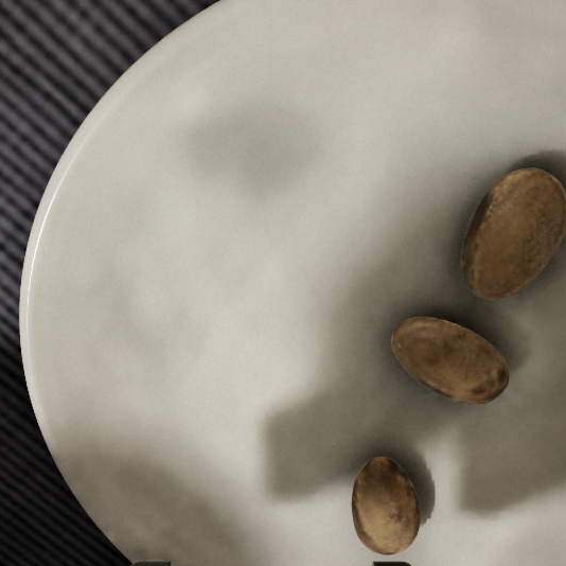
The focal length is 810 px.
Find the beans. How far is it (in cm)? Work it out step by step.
Location: (518, 243)
Edge pixels: (482, 297), (544, 171)
Size in pixels = √((544 - 482)² + (297 - 171)²) = 140 px
Real size ≈ 2.1 cm
Depth = focal length · real size / size in pixels = 810 · 2.1 / 140 = 12.2 cm
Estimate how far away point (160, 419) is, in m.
0.151
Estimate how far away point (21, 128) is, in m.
0.134
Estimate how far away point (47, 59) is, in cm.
12.8
